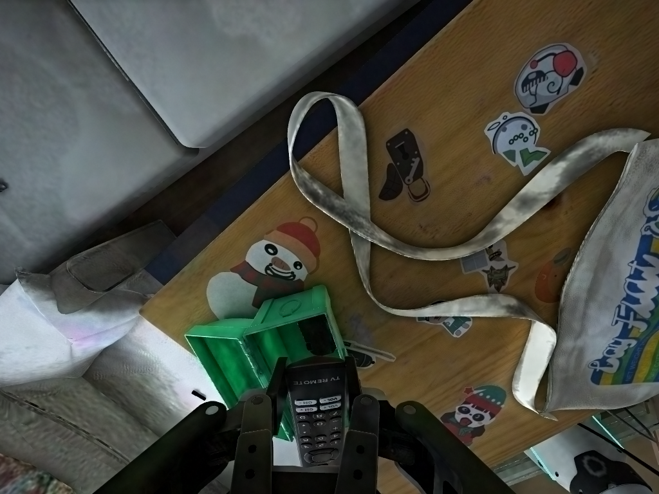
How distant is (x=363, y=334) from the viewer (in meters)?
0.308

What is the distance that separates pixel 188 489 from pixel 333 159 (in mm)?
229

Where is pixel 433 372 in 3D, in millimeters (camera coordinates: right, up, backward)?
(128, -155, -329)

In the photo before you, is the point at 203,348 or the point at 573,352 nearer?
the point at 203,348

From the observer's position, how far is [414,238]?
270 mm

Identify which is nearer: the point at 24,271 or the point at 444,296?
the point at 444,296

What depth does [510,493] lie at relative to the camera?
0.264 feet

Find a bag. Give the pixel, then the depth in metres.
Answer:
[613, 280], 0.286 metres

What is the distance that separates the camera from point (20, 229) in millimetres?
781

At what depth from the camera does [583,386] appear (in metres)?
0.338

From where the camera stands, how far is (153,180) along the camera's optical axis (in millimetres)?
795

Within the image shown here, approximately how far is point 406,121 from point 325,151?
75 millimetres

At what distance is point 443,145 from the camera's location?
240 mm

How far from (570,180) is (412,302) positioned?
178 mm

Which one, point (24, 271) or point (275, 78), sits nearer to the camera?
point (275, 78)

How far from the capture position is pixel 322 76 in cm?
103.7

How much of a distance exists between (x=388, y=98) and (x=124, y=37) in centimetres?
76.7

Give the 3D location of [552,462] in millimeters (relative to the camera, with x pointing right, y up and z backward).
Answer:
(458, -444, -549)
